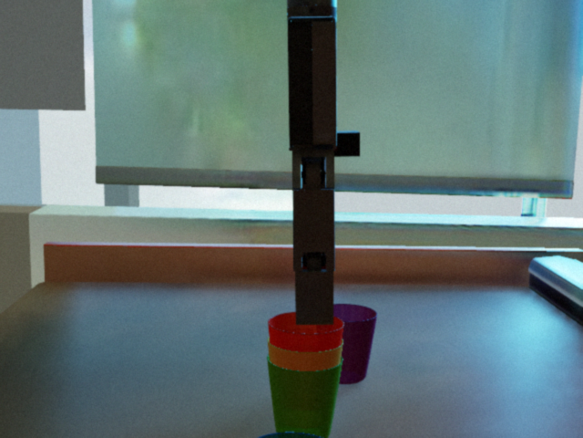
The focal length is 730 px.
How far away does pixel (320, 197) sit from the point where this was shot? 64.2 centimetres.
Work out how far the green plastic cup at (305, 393) is from the camera's viewpoint. 71.6 centimetres.
Give the 3D distance separating pixel (135, 343) and the green plastic cup at (305, 393). 39.9 centimetres.
What's the camera's distance to pixel (557, 403)? 85.9 centimetres.
Could you estimate how far pixel (407, 280) is from the camera? 141.7 centimetres.
How much distance lies between pixel (138, 409) and pixel (320, 197), point to point? 35.2 centimetres.
